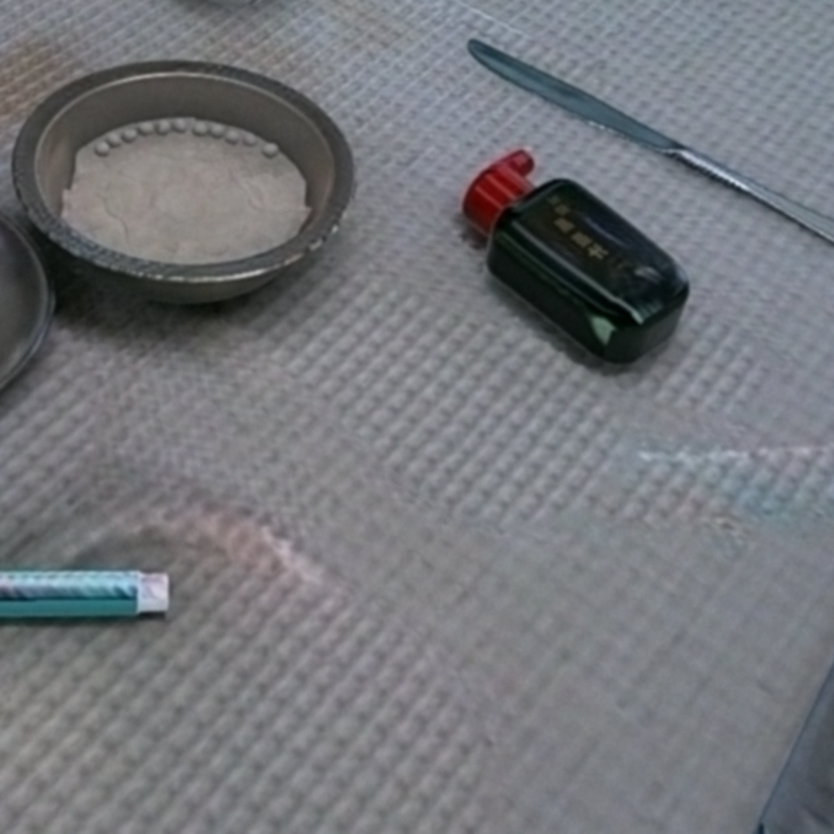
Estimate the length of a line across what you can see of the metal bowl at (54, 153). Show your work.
True span ≈ 13.4 cm
Opposite edges: (13, 181), (357, 181)
Span in the image = 357 − 13 = 344 px
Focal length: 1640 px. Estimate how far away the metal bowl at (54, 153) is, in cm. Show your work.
Distance = focal length × true span / span in the image = 1640 × 13.4 / 344 = 63.9 cm
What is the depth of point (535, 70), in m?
0.78
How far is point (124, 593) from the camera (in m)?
0.53
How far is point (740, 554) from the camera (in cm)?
58.4
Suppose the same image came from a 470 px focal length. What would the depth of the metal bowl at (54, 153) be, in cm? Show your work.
Distance = focal length × true span / span in the image = 470 × 13.4 / 344 = 18.3 cm
